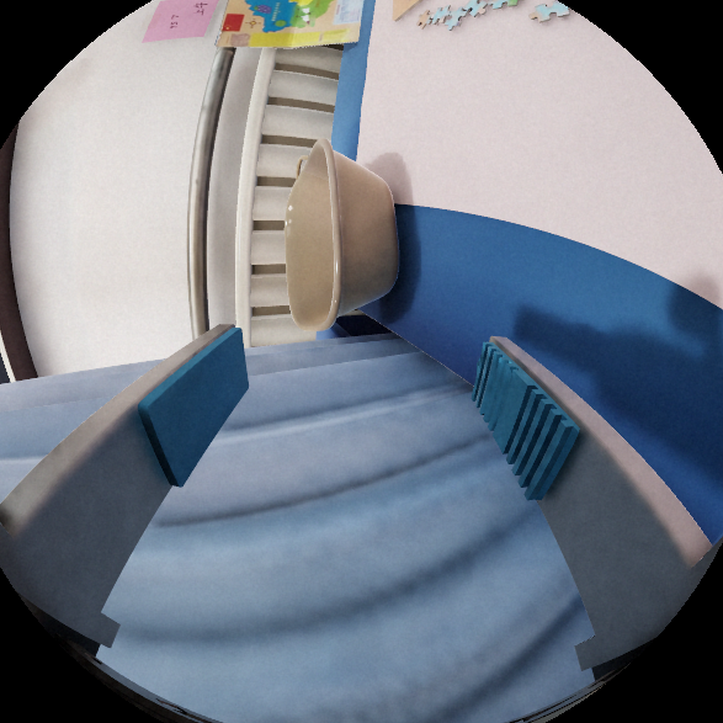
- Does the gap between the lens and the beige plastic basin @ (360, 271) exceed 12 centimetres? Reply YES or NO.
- YES
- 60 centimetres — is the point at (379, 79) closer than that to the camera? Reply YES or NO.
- YES
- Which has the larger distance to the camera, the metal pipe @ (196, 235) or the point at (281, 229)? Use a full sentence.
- Checking the metal pipe @ (196, 235) against the point at (281, 229), the farther from the camera turns out to be the point at (281, 229).
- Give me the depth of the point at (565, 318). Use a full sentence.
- From the viewpoint of this photo, the point at (565, 318) is 13.4 centimetres away.
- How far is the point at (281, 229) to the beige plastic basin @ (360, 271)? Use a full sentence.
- The real-world distance between the point at (281, 229) and the beige plastic basin @ (360, 271) is approximately 32.1 centimetres.
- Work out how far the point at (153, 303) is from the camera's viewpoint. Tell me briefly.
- The point at (153, 303) is at a depth of 45.8 centimetres.
